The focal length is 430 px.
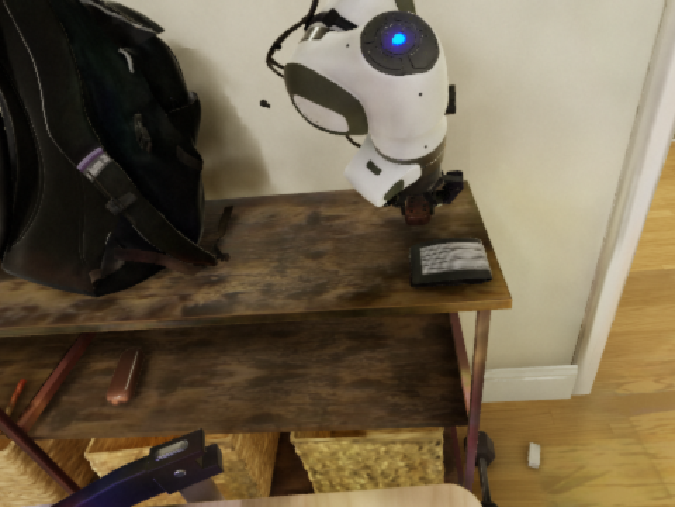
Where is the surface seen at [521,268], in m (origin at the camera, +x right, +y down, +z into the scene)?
(0.435, 0.035, 0.998)

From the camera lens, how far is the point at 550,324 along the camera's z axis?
1.10 meters

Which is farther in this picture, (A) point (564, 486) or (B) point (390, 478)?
(A) point (564, 486)

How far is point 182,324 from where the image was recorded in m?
0.63

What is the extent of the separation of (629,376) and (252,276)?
124.6 centimetres

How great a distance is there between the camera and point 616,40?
2.333ft

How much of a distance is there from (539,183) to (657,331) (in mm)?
949

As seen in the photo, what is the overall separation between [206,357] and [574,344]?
952 millimetres

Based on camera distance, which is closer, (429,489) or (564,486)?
(429,489)

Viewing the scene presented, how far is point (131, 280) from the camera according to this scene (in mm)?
695

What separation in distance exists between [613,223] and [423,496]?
884 mm

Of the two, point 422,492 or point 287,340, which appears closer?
point 422,492

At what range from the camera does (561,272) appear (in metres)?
1.00

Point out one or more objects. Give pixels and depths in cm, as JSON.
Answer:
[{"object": "glasses case", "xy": [128, 382], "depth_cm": 92.2}, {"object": "black backpack", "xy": [103, 69], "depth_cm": 63.7}]

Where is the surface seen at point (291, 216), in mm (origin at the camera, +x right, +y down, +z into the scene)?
(-84, -70, 819)

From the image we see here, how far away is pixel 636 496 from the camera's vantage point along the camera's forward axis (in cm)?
102.0

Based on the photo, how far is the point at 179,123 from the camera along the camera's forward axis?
0.69 metres

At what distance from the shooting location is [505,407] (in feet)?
4.16
